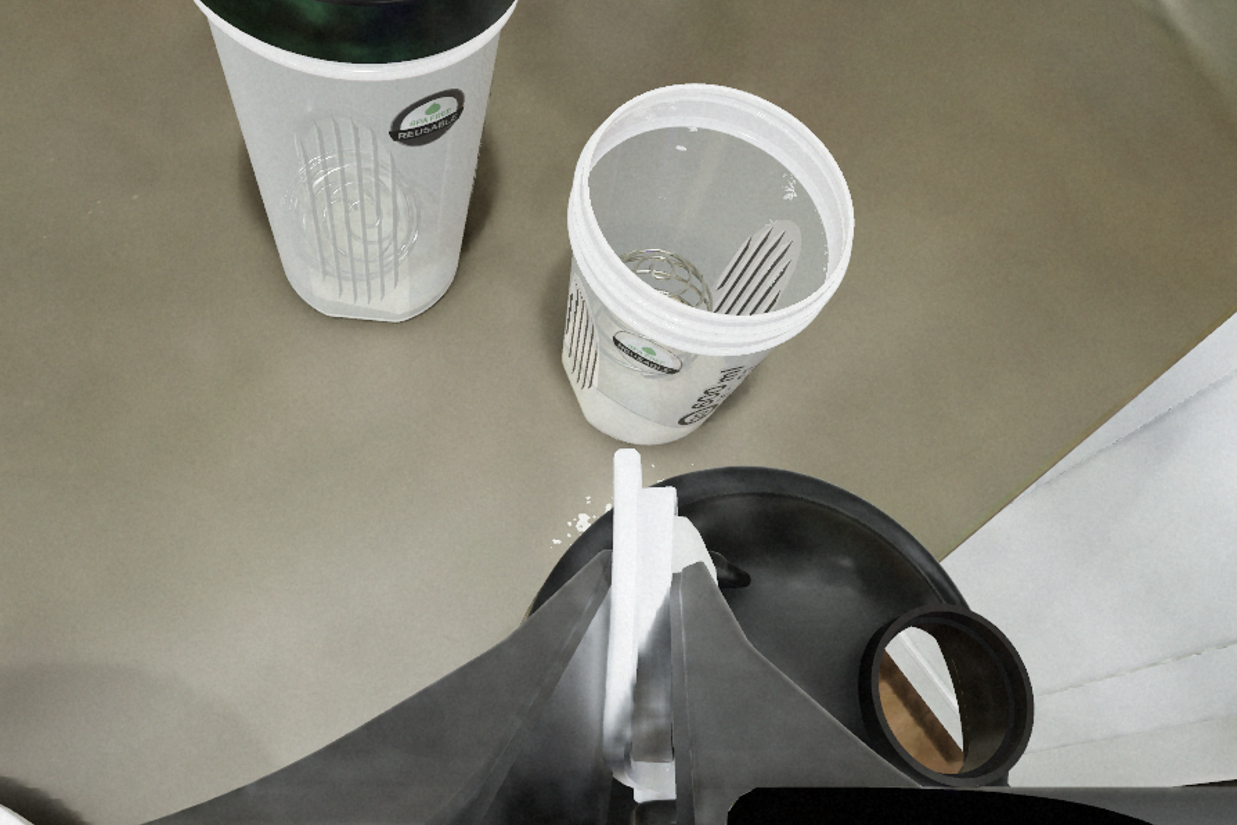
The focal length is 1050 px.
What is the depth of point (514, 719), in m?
0.071
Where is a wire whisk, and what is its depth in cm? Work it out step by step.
Position in the image: (693, 272)
Edge pixels: (626, 252), (712, 295)
Size in the image = √((712 − 626)² + (295 − 252)²) = 96 px
Real size ≈ 3.9 cm
Depth = focal length × real size ÷ size in the image = 1050 × 3.9 ÷ 96 = 42.7 cm
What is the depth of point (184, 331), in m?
0.406
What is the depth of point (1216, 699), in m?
0.849
